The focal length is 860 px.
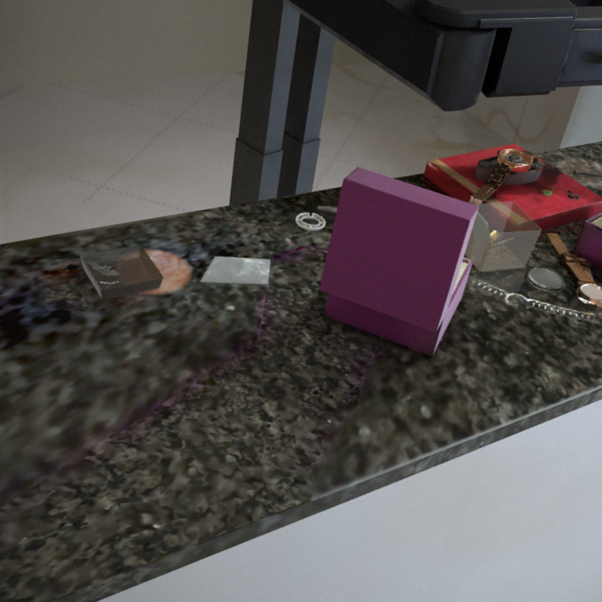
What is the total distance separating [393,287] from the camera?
736mm

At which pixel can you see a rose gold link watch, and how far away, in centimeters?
(509,159), 104.8 centimeters

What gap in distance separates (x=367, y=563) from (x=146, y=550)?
502 millimetres

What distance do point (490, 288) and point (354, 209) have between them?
0.248 metres

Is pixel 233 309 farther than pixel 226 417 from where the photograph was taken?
Yes

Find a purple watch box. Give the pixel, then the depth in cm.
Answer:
(371,272), 73.8 cm

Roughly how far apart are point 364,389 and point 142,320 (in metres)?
0.211

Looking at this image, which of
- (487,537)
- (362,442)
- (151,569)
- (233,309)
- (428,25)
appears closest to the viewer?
(151,569)

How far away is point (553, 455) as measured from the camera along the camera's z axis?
113.4 centimetres

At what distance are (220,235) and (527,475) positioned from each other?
1.744 ft

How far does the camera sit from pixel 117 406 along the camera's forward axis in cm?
68.8

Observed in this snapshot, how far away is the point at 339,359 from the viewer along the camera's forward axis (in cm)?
77.5

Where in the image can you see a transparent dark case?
[124,263]

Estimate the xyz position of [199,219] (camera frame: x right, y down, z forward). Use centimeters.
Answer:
(-11.0, -8.9, 93.4)

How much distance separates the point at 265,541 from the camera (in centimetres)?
87.2

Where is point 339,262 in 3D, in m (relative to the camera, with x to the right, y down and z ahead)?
(0.033, -0.034, 0.746)

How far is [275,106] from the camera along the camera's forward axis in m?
1.443

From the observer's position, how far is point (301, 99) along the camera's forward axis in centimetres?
151.1

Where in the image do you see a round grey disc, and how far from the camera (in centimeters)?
(544, 281), 92.8 centimeters

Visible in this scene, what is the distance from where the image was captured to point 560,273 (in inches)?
37.34

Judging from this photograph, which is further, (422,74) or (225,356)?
(422,74)
